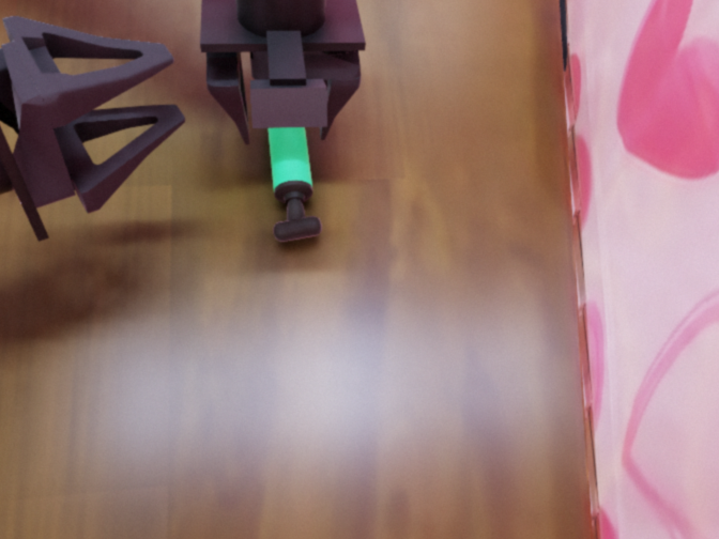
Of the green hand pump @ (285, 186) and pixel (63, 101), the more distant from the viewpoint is the green hand pump @ (285, 186).
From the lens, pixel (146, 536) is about four hundred thirty-three millimetres away.
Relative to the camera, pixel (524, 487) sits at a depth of four hundred sixty-six millimetres.
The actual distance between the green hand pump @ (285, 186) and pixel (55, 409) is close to two hundred nineteen millimetres.
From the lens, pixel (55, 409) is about four hundred fifty-eight millimetres away.
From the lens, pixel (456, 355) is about four hundred ninety-nine millimetres away.
